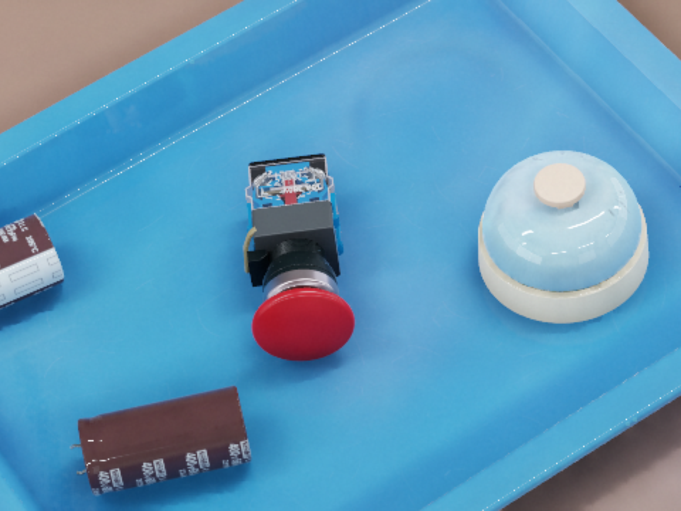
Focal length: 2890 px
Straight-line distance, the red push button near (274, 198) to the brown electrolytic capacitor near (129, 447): 123 mm.
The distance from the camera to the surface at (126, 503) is 1080 mm.
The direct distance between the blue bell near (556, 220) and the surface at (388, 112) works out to 121 mm.
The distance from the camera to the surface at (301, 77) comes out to 1203 mm.
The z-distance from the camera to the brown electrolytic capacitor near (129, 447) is 1062 mm.
